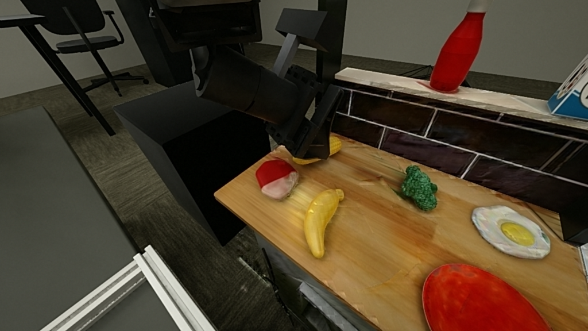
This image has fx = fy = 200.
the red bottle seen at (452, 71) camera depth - 243 mm
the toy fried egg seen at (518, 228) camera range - 226 mm
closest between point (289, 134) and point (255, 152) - Point (289, 134)
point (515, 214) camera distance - 247 mm
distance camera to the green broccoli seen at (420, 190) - 250 mm
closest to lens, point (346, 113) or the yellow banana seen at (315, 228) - The yellow banana seen at (315, 228)
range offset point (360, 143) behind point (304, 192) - 83 mm
